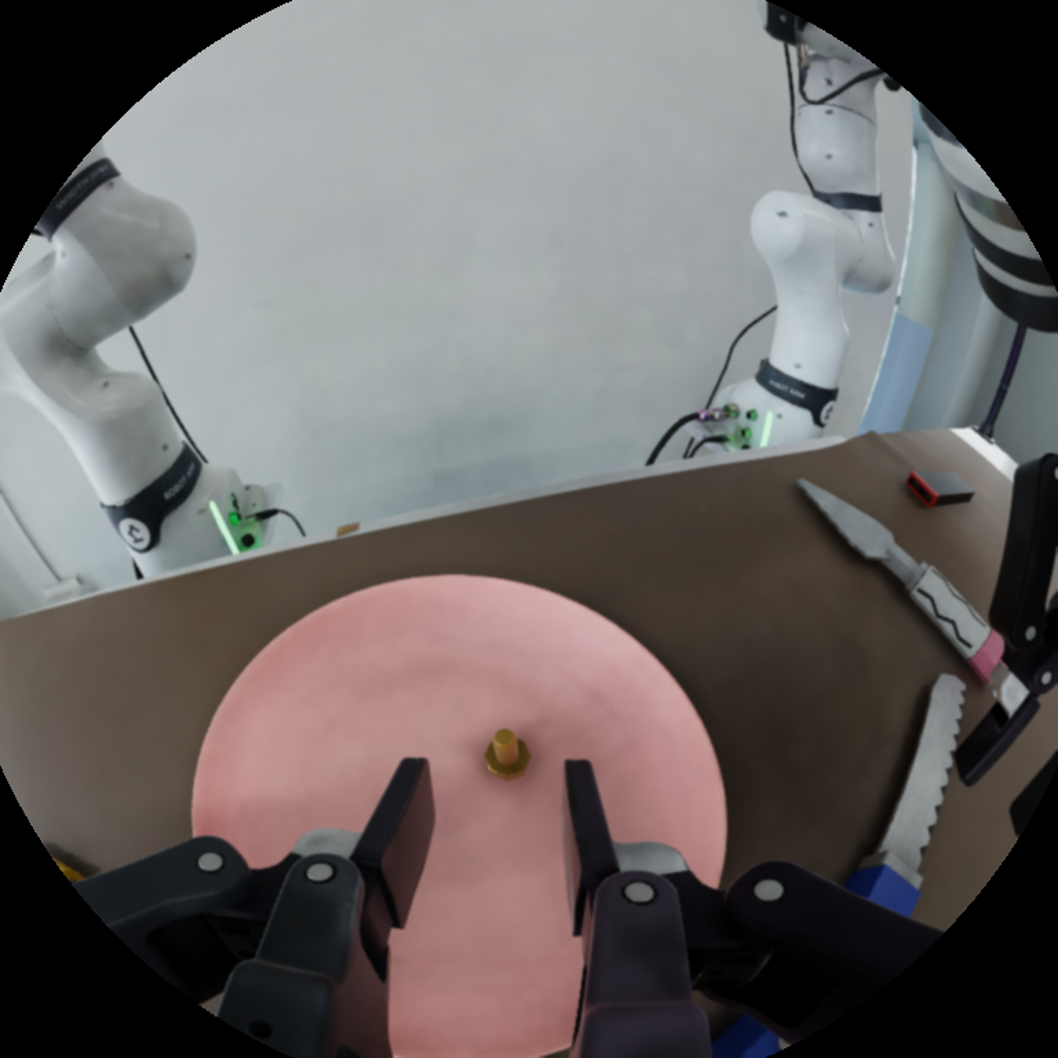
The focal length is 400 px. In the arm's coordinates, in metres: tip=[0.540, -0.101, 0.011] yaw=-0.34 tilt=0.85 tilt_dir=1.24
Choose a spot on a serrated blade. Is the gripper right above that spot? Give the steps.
Serrated blade: pixel (951, 689)
Spot straight below the gripper: (508, 818)
Offset right in the image ≈ 0.252 m
Offset up in the image ≈ 0.012 m
Image right, in the arm's axes = (cos(yaw), sin(yaw)) = (cos(-0.34), sin(-0.34)) = (0.943, -0.333)
Image up, in the arm's axes = (-sin(yaw), cos(yaw)) = (0.333, 0.943)
Move = offset right × image right + offset up × image up = 0.252 × (0.943, -0.333) + 0.012 × (0.333, 0.943) = (0.242, -0.073) m
Target = tip + move = (0.540, -0.101) + (0.242, -0.073) = (0.782, -0.174) m
Distance to move = √(0.242² + (-0.073)²) = 0.253 m
Lined up (within 0.02 m)? 0.253 ≥ 0.02, so no
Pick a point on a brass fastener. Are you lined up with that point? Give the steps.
Brass fastener: pixel (500, 756)
Spot straight below the gripper: (508, 818)
Offset right in the image ≈ -0.003 m
Offset up in the image ≈ 0.019 m
Image right, in the arm's axes = (cos(yaw), sin(yaw)) = (cos(-0.34), sin(-0.34)) = (0.943, -0.333)
Image up, in the arm's axes = (-sin(yaw), cos(yaw)) = (0.333, 0.943)
Move = offset right × image right + offset up × image up = -0.003 × (0.943, -0.333) + 0.019 × (0.333, 0.943) = (0.003, 0.019) m
Target = tip + move = (0.540, -0.101) + (0.003, 0.019) = (0.543, -0.082) m
Distance to move = √(0.003² + 0.019²) = 0.019 m
Lined up (within 0.02 m)? 0.019 < 0.02, so yes
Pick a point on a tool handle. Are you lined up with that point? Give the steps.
Tool handle: pixel (934, 586)
Spot straight below the gripper: (508, 818)
Offset right in the image ≈ 0.280 m
Offset up in the image ≈ 0.081 m
Image right, in the arm's axes = (cos(yaw), sin(yaw)) = (cos(-0.34), sin(-0.34)) = (0.943, -0.333)
Image up, in the arm's axes = (-sin(yaw), cos(yaw)) = (0.333, 0.943)
Move = offset right × image right + offset up × image up = 0.280 × (0.943, -0.333) + 0.081 × (0.333, 0.943) = (0.291, -0.017) m
Target = tip + move = (0.540, -0.101) + (0.291, -0.017) = (0.831, -0.118) m
Distance to move = √(0.291² + (-0.017)²) = 0.291 m
Lined up (within 0.02 m)? 0.291 ≥ 0.02, so no
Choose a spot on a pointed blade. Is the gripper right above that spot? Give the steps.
Pointed blade: pixel (871, 542)
Spot straight below the gripper: (508, 818)
Offset right in the image ≈ 0.256 m
Offset up in the image ≈ 0.136 m
Image right, in the arm's axes = (cos(yaw), sin(yaw)) = (cos(-0.34), sin(-0.34)) = (0.943, -0.333)
Image up, in the arm's axes = (-sin(yaw), cos(yaw)) = (0.333, 0.943)
Move = offset right × image right + offset up × image up = 0.256 × (0.943, -0.333) + 0.136 × (0.333, 0.943) = (0.287, 0.043) m
Target = tip + move = (0.540, -0.101) + (0.287, 0.043) = (0.827, -0.058) m
Distance to move = √(0.287² + 0.043²) = 0.290 m
Lined up (within 0.02 m)? 0.290 ≥ 0.02, so no
